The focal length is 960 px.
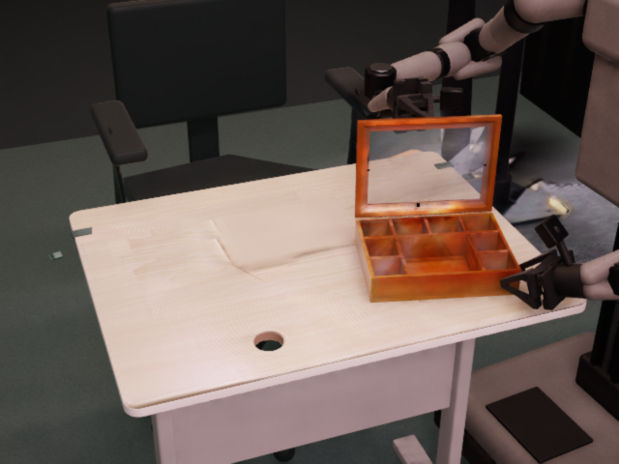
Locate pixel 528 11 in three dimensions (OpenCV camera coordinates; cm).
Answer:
(40.4, -40.8, 176.8)

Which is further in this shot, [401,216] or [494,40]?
[494,40]

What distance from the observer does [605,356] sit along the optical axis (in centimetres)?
214.6

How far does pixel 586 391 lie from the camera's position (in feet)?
7.350

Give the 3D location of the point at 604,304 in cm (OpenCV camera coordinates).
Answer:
(64.8, 15.8, 210.9)

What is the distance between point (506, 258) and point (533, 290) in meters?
0.133

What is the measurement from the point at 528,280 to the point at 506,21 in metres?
0.582

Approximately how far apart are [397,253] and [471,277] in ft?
0.469

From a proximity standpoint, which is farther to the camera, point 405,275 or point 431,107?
point 431,107

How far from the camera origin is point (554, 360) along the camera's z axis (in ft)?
7.697

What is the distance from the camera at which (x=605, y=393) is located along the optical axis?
217.8 centimetres

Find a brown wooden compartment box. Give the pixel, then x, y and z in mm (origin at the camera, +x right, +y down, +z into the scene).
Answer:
(454, 157), at (261, -135, 1733)

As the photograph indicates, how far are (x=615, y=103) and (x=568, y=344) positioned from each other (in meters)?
0.823

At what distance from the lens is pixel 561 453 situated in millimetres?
2074

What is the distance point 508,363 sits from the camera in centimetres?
233.3

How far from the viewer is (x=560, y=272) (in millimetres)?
1553

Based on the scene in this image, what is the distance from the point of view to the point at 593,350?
2.181 metres

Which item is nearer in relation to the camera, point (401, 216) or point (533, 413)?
point (401, 216)
